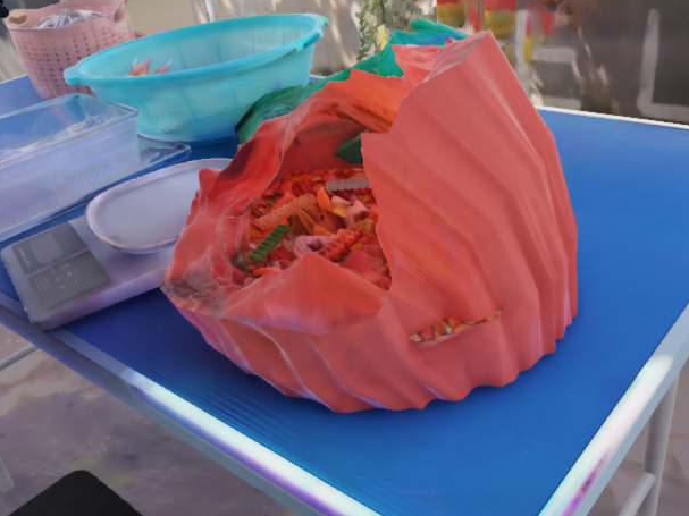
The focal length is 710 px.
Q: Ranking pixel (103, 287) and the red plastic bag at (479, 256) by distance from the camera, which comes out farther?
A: Pixel (103, 287).
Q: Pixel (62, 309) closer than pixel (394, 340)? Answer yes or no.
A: No.
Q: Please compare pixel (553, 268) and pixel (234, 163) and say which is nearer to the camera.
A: Pixel (553, 268).
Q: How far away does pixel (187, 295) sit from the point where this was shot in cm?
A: 47.3 cm.
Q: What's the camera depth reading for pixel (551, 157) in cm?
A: 43.4 cm.
